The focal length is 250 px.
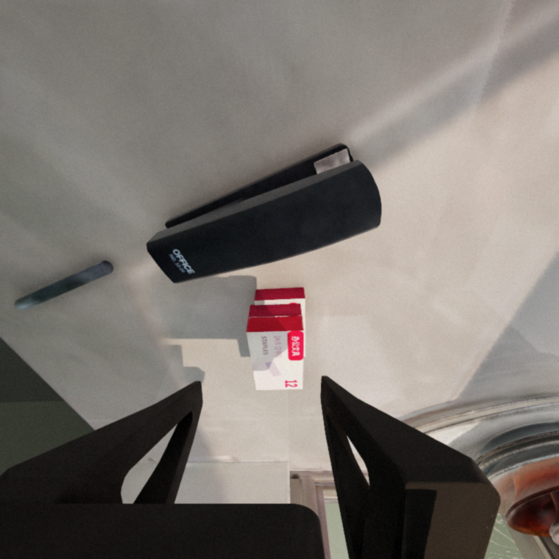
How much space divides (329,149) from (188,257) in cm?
9.5

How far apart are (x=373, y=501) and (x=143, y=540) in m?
0.05

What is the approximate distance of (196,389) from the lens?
119 millimetres

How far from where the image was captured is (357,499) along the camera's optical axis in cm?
8.8

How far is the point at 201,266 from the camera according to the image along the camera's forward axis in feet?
0.43

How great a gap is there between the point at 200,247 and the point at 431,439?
4.50 inches

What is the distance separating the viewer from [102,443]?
0.07 m

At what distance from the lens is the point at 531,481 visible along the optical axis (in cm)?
27.9

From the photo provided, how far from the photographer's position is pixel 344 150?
0.13 m

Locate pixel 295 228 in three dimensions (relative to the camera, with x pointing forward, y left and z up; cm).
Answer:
(10.7, -0.7, 2.2)

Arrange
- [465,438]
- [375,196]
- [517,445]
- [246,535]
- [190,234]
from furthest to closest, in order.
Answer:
[465,438], [517,445], [190,234], [375,196], [246,535]

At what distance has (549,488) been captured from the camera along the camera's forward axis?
25.0 centimetres

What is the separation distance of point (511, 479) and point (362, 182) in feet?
1.53

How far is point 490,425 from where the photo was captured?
27.8 centimetres

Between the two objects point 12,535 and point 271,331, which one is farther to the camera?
point 271,331

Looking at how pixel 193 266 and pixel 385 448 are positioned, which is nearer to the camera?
pixel 385 448

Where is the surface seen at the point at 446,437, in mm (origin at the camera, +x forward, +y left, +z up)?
(295, -200, -188)
